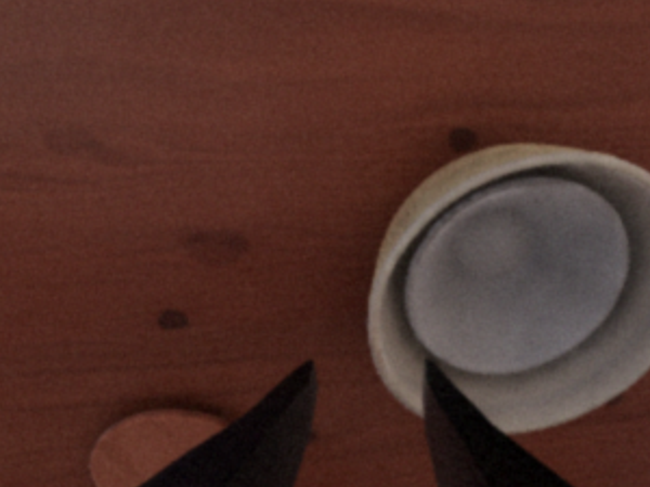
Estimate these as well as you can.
(1) depth from camera for the white bowl at (553, 269)
Roughly is fine. Answer in a sentence.
Solution: The distance from the camera to the white bowl at (553, 269) comes out to 0.19 m.
(2) From the camera's point of view, which is nearer: the spot at pixel (235, 477) or the spot at pixel (237, 44)? Answer in a sentence.
Solution: Of the spot at pixel (235, 477) and the spot at pixel (237, 44), the shallower in depth is the spot at pixel (235, 477).
(3) Distance between the spot at pixel (239, 468) and the white bowl at (553, 269) please
Roughly is fine. Answer in a sentence.
Solution: As the crow flies, the spot at pixel (239, 468) to the white bowl at (553, 269) is 0.16 m.
